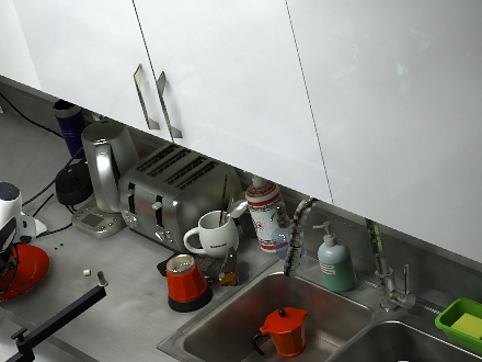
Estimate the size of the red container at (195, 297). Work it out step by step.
Real size ~ 14.1 cm
Edge pixels: (188, 254), (191, 311)
Size in the image = sqrt((191 - 188)**2 + (311 - 254)**2) = 57 px
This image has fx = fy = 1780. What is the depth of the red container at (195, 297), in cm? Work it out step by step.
Distance = focal length * real size / size in the image = 1780 * 14.1 / 57 = 440.3 cm
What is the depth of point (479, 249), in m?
3.485
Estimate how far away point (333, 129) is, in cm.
364.4
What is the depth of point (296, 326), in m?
4.424
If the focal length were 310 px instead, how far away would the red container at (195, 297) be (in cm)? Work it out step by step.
Distance = focal length * real size / size in the image = 310 * 14.1 / 57 = 76.7 cm
